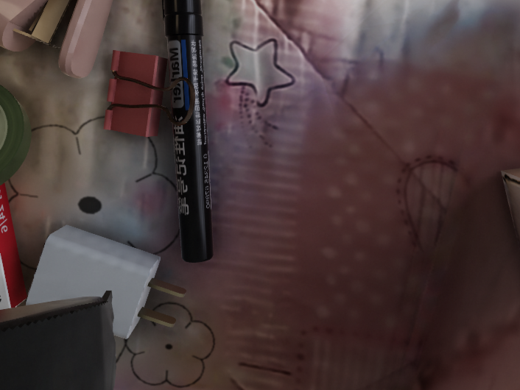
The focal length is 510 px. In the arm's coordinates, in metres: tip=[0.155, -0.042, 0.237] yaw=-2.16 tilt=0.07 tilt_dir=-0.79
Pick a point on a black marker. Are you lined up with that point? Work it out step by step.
Black marker: at (191, 184)
Spot straight below the gripper: (305, 182)
Gap right in the image ≈ -0.046 m
Gap up in the image ≈ 0.002 m
Image right, in the arm's axes = (cos(yaw), sin(yaw)) = (cos(-2.16), sin(-2.16)) = (-0.556, -0.831)
Image up, in the arm's axes = (-sin(yaw), cos(yaw)) = (0.831, -0.556)
Move = gap right × image right + gap up × image up = -0.046 × (-0.556, -0.831) + 0.002 × (0.831, -0.556) = (0.027, 0.037) m
Target = tip + move = (0.155, -0.042) + (0.027, 0.037) = (0.182, -0.005) m
Length of the move = √(0.027² + 0.037²) = 0.046 m
Lined up (within 0.02 m)? 0.046 ≥ 0.02, so no
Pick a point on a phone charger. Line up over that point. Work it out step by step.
Phone charger: at (77, 254)
Spot straight below the gripper: (305, 182)
Gap right in the image ≈ -0.090 m
Gap up in the image ≈ -0.024 m
Image right, in the arm's axes = (cos(yaw), sin(yaw)) = (cos(-2.16), sin(-2.16)) = (-0.556, -0.831)
Image up, in the arm's axes = (-sin(yaw), cos(yaw)) = (0.831, -0.556)
Move = gap right × image right + gap up × image up = -0.090 × (-0.556, -0.831) + (-0.024) × (0.831, -0.556) = (0.030, 0.088) m
Target = tip + move = (0.155, -0.042) + (0.030, 0.088) = (0.185, 0.046) m
Length of the move = √(0.030² + 0.088²) = 0.093 m
Lined up to begin with (within 0.02 m)? 0.093 ≥ 0.02, so no
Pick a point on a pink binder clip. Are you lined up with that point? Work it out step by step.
Pink binder clip: at (141, 107)
Spot straight below the gripper: (305, 182)
Gap right in the image ≈ -0.066 m
Gap up in the image ≈ 0.033 m
Image right, in the arm's axes = (cos(yaw), sin(yaw)) = (cos(-2.16), sin(-2.16)) = (-0.556, -0.831)
Image up, in the arm's axes = (-sin(yaw), cos(yaw)) = (0.831, -0.556)
Move = gap right × image right + gap up × image up = -0.066 × (-0.556, -0.831) + 0.033 × (0.831, -0.556) = (0.064, 0.036) m
Target = tip + move = (0.155, -0.042) + (0.064, 0.036) = (0.219, -0.006) m
Length of the move = √(0.064² + 0.036²) = 0.073 m
Lined up (within 0.02 m)? 0.073 ≥ 0.02, so no
